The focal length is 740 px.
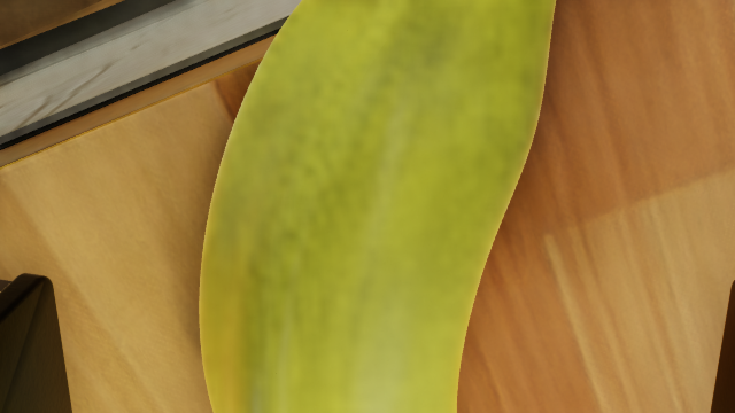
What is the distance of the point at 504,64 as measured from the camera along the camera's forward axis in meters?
0.064

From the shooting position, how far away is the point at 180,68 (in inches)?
3.91

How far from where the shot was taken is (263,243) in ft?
0.216

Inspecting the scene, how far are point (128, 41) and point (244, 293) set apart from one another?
9.4 cm

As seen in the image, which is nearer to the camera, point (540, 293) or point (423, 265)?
point (423, 265)

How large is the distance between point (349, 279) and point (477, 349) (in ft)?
0.155

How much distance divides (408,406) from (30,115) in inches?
2.86

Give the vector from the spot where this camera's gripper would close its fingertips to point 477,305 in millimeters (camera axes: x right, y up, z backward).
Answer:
(13, -1, -19)

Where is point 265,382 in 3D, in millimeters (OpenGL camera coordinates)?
(-9, -16, -69)

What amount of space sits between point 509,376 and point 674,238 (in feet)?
0.100

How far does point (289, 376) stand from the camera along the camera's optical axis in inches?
2.67

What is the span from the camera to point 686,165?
0.312 ft

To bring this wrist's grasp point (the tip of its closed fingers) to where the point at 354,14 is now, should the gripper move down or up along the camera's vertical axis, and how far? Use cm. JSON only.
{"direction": "up", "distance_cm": 2.9}

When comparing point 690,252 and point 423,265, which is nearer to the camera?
point 423,265

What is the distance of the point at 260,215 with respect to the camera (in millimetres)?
67

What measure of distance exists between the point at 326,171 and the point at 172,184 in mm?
38

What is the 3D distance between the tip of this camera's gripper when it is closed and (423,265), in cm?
1.9

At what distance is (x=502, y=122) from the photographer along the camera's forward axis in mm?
65

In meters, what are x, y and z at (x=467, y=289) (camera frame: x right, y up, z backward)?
(0.010, -0.008, -0.072)

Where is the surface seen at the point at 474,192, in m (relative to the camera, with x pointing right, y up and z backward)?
(0.010, 0.001, -0.066)

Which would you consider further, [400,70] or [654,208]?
[654,208]

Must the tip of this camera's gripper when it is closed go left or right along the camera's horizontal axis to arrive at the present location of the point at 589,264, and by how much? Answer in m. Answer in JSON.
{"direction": "right", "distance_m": 0.028}

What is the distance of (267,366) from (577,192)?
49mm

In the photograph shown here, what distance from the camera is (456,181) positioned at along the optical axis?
2.53 inches

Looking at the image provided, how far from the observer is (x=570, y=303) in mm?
103
